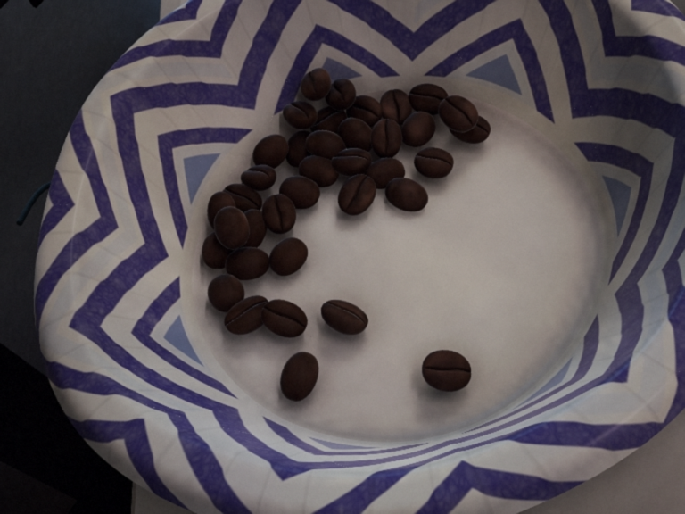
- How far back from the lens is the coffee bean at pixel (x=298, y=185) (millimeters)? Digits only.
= 199
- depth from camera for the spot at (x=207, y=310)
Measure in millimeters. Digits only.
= 193
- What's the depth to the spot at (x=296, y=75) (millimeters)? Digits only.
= 210
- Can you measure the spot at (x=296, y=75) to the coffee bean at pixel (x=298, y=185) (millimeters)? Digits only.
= 32
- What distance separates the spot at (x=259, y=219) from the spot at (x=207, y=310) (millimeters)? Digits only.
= 26
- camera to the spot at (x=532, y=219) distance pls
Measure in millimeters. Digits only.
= 188
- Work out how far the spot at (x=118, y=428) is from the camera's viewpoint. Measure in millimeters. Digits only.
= 142
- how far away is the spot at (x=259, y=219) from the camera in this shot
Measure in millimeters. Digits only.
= 197
